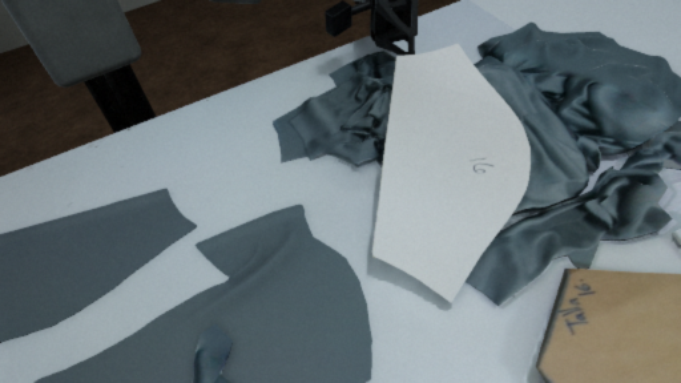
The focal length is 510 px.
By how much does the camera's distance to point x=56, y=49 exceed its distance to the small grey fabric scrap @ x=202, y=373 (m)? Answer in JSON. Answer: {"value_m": 0.354}
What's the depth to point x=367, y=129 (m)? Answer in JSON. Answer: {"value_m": 0.759}
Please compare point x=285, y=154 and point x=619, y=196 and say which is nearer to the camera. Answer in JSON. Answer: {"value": "point x=619, y=196"}
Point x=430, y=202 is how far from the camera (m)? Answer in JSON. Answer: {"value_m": 0.630}
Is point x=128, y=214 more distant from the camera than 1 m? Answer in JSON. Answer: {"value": false}
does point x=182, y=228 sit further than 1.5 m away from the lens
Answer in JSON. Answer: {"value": false}
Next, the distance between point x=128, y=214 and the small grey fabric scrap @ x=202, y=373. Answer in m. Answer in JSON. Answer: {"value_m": 0.292}
